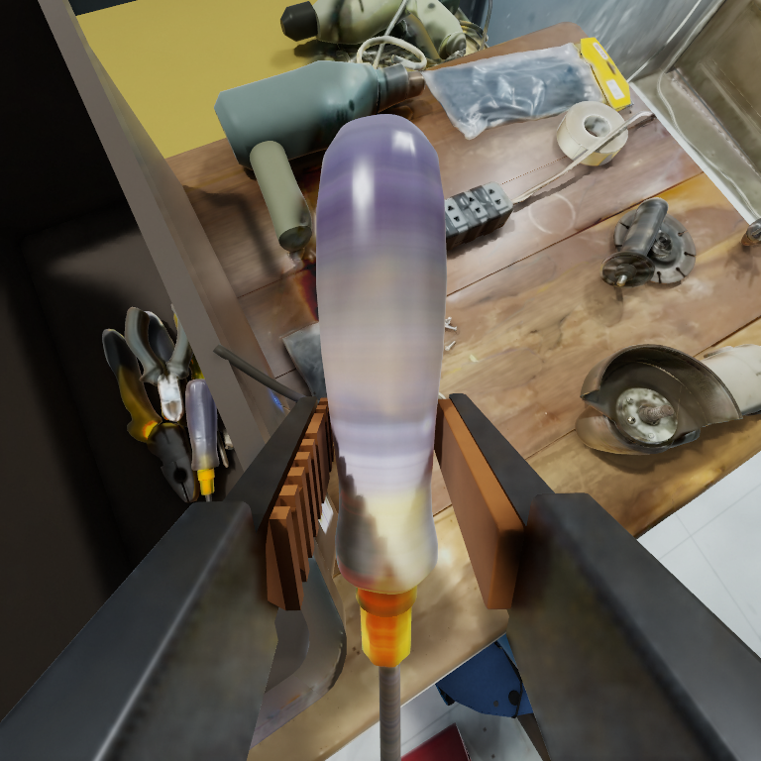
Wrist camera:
- So how far away from us is the angle grinder at (665, 403) in this picture? (in centimetres)
= 28.2
- How far is the purple screwdriver at (202, 405) from the end effector fingertips? (in centimetres)
= 27.6
- What lateral offset do the fingertips have to make up to be aligned with the angle grinder at (665, 403)? (in centimetres) Positive means left.
= -26.8
